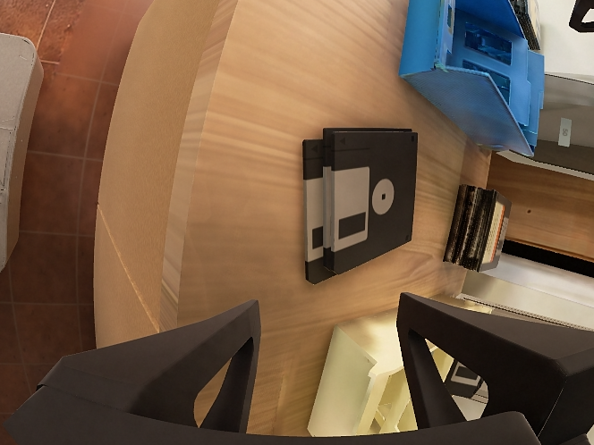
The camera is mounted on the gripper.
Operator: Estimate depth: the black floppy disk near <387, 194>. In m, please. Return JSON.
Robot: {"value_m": 0.224}
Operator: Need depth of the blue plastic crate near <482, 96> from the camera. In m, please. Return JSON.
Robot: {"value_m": 0.206}
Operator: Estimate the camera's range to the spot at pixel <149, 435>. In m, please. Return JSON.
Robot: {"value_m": 0.029}
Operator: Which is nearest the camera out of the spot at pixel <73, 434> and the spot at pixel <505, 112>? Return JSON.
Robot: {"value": "spot at pixel <73, 434>"}
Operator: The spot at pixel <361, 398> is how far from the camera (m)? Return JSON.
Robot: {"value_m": 0.192}
